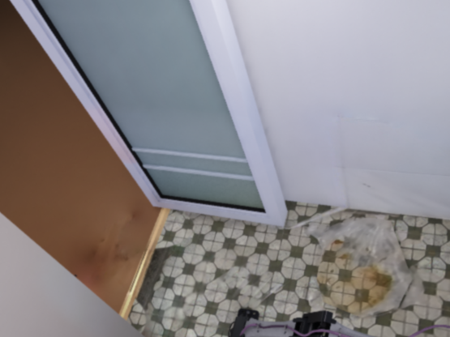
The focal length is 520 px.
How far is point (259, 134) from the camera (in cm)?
147.9
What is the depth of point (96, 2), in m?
1.227
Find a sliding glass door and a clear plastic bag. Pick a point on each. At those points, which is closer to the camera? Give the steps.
Sliding glass door: at (188, 110), depth ≈ 148.5 cm
Clear plastic bag: at (361, 278), depth ≈ 170.0 cm
Compare the depths: 148.5 < 170.0
Closer to the camera: sliding glass door
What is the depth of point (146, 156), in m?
1.793
